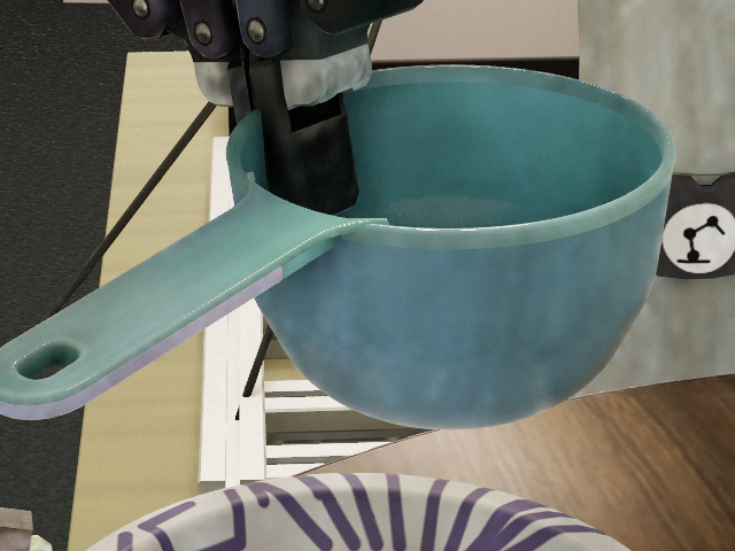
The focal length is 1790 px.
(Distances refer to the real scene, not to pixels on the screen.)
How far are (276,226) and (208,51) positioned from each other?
0.221 feet

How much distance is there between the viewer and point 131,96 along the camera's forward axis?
1.551 meters

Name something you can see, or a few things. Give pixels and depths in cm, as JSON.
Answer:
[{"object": "teal scoop", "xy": [538, 274], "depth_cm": 33.1}]

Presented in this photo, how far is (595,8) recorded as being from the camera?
878mm

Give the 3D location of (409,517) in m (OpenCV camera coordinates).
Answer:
(0.010, 0.059, 0.436)

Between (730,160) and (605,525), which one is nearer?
(605,525)

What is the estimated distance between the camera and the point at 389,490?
1.436ft

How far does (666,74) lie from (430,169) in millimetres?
477

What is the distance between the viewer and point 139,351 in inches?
11.73

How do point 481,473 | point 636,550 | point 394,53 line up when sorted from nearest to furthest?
point 636,550 < point 481,473 < point 394,53

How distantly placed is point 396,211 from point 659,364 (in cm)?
53.1

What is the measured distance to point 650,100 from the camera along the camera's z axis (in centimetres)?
87.3

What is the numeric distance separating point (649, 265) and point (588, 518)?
156 mm

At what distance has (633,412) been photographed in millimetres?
549

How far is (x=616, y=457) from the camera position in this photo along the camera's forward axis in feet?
1.722

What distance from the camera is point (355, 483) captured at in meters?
0.440

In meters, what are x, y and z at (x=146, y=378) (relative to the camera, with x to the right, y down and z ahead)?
(-0.133, 0.062, 1.082)

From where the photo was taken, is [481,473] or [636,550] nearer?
[636,550]
